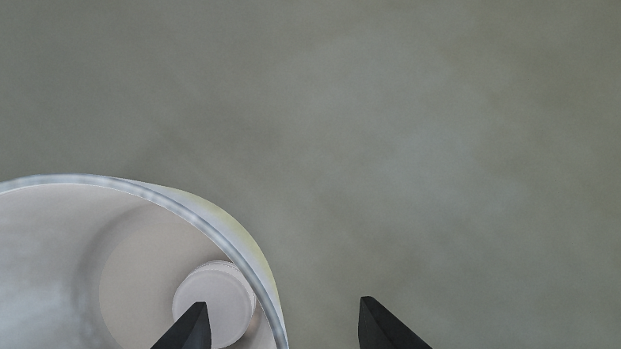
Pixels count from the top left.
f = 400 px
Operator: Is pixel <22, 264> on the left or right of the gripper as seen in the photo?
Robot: left
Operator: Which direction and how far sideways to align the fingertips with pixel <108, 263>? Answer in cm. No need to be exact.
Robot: left by 7
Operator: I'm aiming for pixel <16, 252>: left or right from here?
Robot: left
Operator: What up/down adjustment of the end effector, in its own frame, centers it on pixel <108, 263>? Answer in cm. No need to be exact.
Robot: down by 2
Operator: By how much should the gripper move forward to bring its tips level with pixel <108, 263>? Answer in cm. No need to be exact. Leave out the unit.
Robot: 5
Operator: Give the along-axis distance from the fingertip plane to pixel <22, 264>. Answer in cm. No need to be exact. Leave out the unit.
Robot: 2
